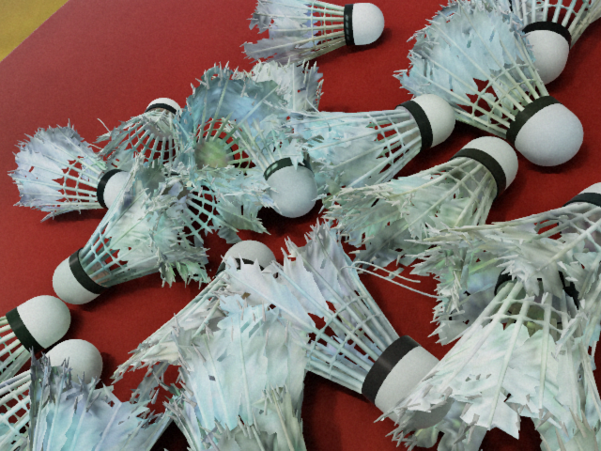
Input: Is the white shuttlecock @ (269, 430) more remote from the camera than the point at (391, 66)? Answer yes or no.
Output: no
Input: What's the distance to the point at (466, 219) from the camera position? Report lengths in cm. Answer in a sentence.
Output: The point at (466, 219) sits about 19.3 centimetres away.
Input: closer one? the point at (45, 341) / the point at (467, 270)
Answer in a sentence.
Output: The point at (467, 270) sits closer.
Input: What depth would a depth sensor at the camera report for the point at (115, 90)? Report lengths in cm. Tell me briefly.
Output: 43.7 centimetres or so.
Input: Using depth, how far is the white shuttlecock @ (269, 430) from the point at (115, 90)? Report lengths in cm. Answer in a sentence.
Output: I get 36.7 centimetres.
Input: What is the depth value of the point at (533, 178)? Report lengths in cm. Tell me briefly.
Output: Depth: 23.0 centimetres.
Input: Please report the distance between the lens and the point at (382, 366). Report lengths in cm. Tell me briefly.
Output: Looks like 16.9 centimetres.
